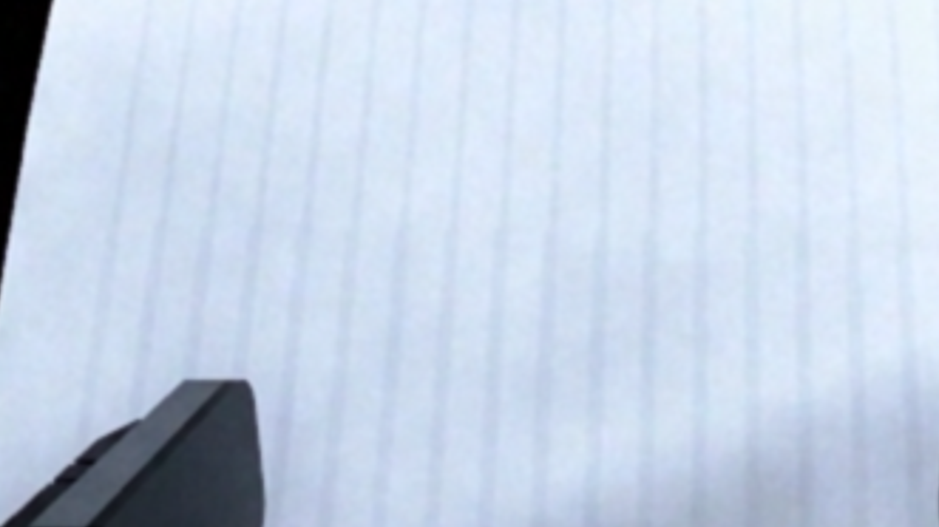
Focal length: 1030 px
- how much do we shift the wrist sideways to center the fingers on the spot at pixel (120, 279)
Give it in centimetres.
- left by 7.8 centimetres
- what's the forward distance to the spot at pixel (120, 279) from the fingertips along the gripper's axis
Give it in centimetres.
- 3.6 centimetres
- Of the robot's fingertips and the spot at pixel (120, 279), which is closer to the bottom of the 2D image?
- the robot's fingertips
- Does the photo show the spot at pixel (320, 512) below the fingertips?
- yes
